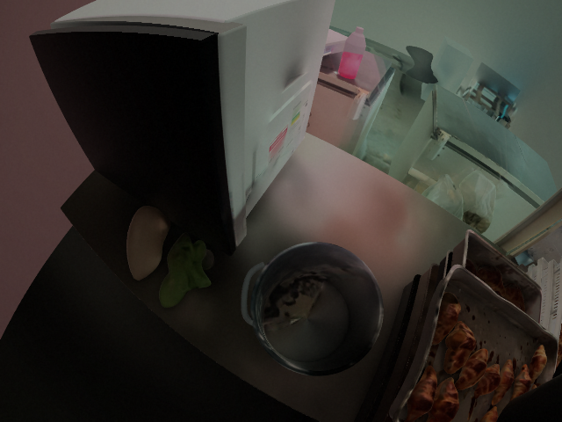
Camera distance of the surface at [490, 252]?
Options: 70.6 centimetres | 45.9 centimetres
45.9 centimetres
Camera distance of the metal cooking pot at [330, 307]?
Options: 105.6 centimetres | 223.8 centimetres | 49.8 centimetres
49.8 centimetres
Camera distance of the croissant at [428, 384]?
Options: 60.8 centimetres | 28.3 centimetres
28.3 centimetres
Camera distance of the surface at [449, 405]?
Options: 25.6 centimetres | 47.4 centimetres | 13.8 centimetres
25.6 centimetres
Camera distance of the boxy appliance at [220, 106]?
Options: 45.4 centimetres | 26.4 centimetres | 15.3 centimetres
26.4 centimetres
